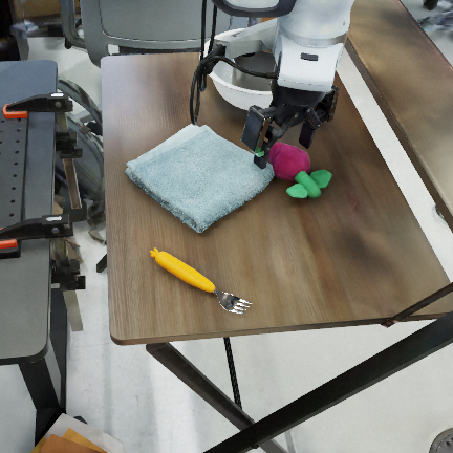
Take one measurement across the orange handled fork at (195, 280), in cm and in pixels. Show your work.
Physical span ≈ 14.4 cm
Edge pixels: (151, 254), (245, 310)
Apparent span = sqrt((245 - 151)^2 + (310 - 254)^2) = 109 px
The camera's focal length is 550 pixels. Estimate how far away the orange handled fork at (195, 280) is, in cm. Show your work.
Distance = focal length * physical span / apparent span = 550 * 14.4 / 109 = 72.7 cm
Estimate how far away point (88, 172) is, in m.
1.613
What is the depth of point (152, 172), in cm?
81.1
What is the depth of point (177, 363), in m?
0.716
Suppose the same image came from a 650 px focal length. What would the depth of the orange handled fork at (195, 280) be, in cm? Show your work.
Distance = focal length * physical span / apparent span = 650 * 14.4 / 109 = 85.9 cm
